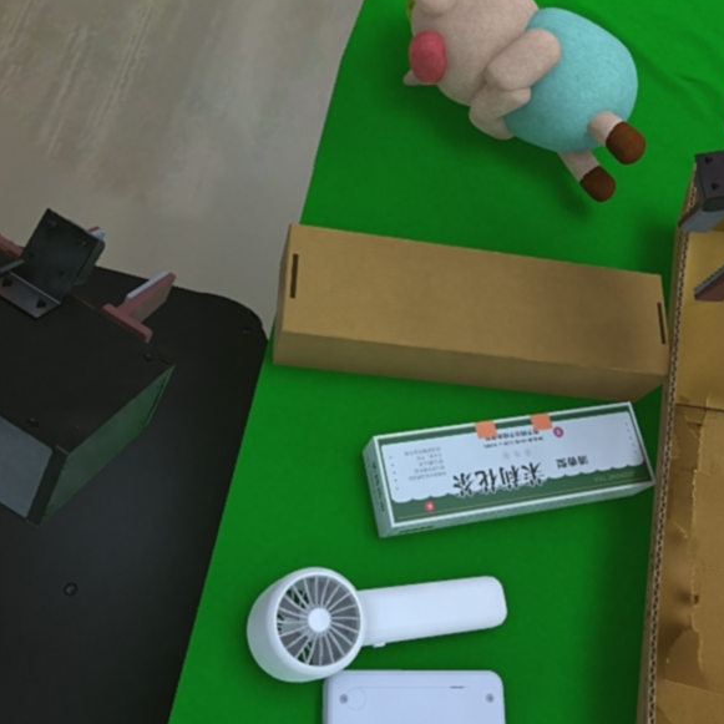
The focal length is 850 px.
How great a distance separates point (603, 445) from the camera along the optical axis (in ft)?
1.867

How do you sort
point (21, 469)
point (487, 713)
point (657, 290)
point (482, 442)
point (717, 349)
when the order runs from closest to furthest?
point (21, 469), point (487, 713), point (482, 442), point (657, 290), point (717, 349)

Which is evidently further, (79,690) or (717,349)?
(79,690)

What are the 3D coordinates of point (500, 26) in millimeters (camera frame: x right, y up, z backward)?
(100, 243, -612)

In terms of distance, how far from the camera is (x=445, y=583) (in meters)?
0.520

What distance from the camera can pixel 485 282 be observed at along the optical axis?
0.571 meters

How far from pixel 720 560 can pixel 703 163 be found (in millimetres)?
278

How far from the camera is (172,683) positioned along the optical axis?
2.902ft

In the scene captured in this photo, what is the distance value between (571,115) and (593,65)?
0.122ft

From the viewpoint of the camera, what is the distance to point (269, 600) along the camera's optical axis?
1.536 ft

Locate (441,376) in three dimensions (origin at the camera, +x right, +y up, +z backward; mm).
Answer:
(55, -10, -589)

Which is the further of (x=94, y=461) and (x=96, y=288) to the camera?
(x=96, y=288)

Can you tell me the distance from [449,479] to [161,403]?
53.7cm

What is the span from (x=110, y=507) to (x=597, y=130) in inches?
25.16

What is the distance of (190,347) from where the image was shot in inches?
40.31

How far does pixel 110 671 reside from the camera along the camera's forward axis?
87.7 cm

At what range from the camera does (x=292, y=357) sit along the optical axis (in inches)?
22.27
